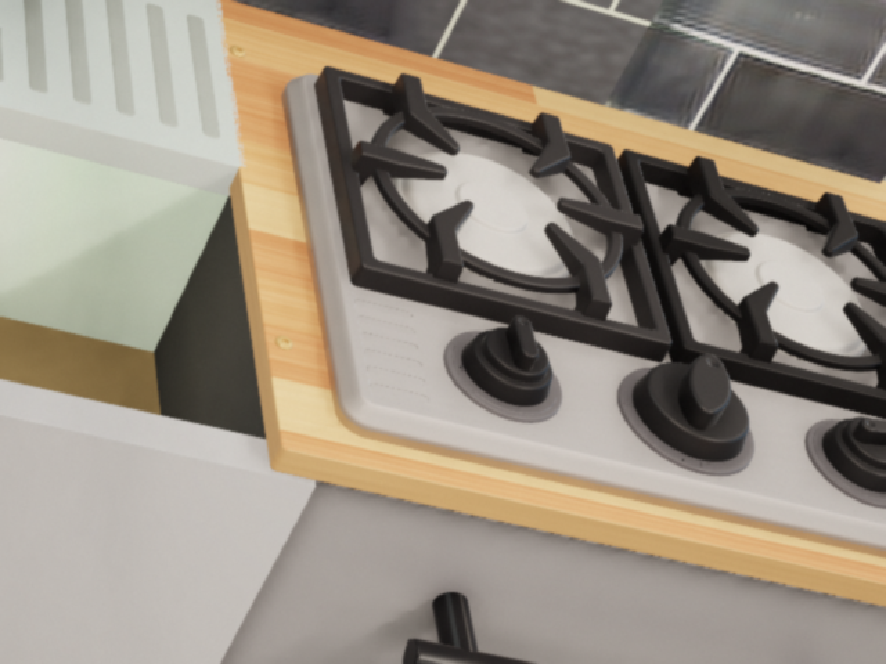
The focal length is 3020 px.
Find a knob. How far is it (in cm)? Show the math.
Location: (519, 378)
Endpoints: (490, 330), (528, 406)
Size in the image = √((528 − 490)² + (406 − 330)²) = 85 px
Actual size ≈ 3.3 cm
Distance from the camera = focal length × actual size ÷ size in the image = 3020 × 3.3 ÷ 85 = 117.2 cm
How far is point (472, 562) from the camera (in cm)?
114.9
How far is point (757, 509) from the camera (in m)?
1.170
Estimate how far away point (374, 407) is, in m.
1.111
